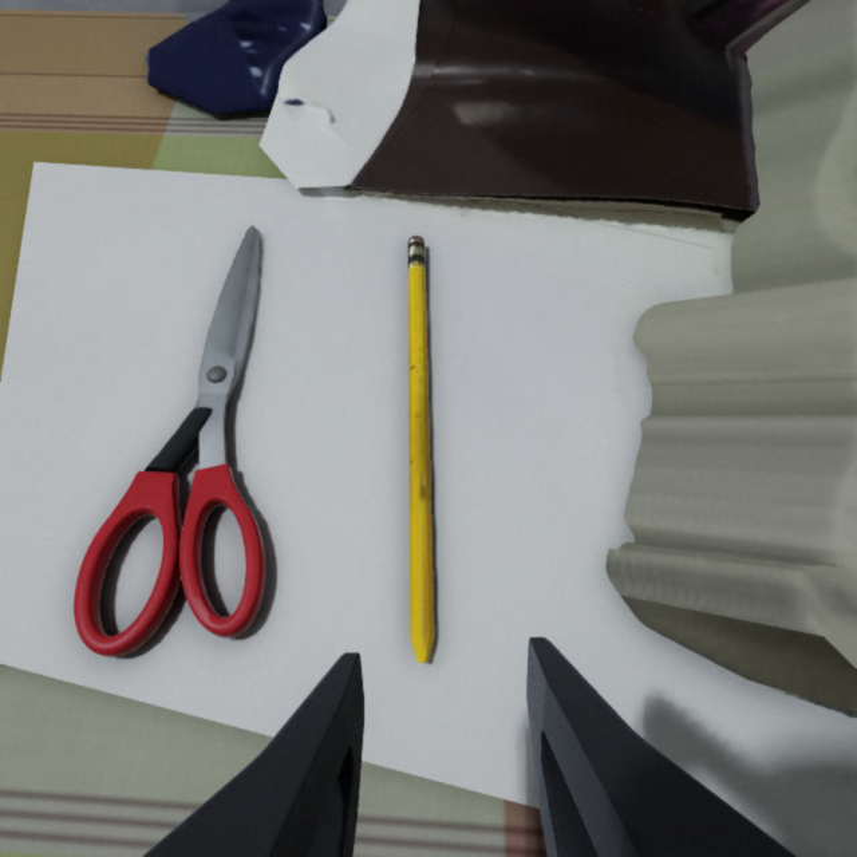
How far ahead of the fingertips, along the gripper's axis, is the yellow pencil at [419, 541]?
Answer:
92 mm
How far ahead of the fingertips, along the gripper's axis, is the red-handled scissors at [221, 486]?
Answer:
107 mm
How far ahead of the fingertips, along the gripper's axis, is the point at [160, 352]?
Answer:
162 mm
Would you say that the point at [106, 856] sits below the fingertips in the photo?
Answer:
yes
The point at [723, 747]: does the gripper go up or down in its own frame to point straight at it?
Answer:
down
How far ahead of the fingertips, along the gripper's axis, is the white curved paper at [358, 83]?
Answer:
262 mm
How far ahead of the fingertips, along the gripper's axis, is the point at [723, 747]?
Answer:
48 mm
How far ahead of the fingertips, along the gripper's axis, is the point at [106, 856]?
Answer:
29 mm
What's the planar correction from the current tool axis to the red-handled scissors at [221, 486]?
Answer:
left by 78 mm, down by 20 mm
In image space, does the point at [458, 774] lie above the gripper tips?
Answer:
no
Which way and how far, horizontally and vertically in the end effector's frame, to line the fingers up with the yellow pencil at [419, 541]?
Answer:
left by 7 mm, down by 33 mm
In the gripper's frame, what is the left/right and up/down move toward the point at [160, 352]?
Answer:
left by 117 mm, up by 14 mm
